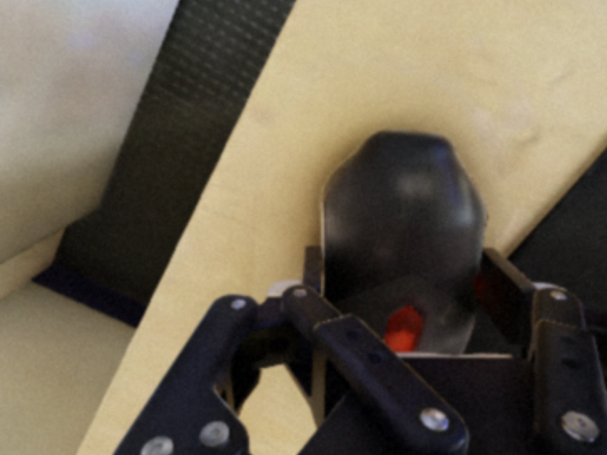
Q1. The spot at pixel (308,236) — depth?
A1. approximately 18 cm

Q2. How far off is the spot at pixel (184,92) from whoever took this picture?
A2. approximately 88 cm

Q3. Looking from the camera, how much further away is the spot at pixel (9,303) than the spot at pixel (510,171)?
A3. approximately 74 cm

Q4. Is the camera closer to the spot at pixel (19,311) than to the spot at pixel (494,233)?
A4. no

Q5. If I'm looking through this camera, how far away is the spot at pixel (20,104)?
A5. approximately 53 cm

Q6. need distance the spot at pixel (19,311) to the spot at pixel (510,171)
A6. approximately 106 cm

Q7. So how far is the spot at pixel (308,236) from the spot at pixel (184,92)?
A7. approximately 82 cm

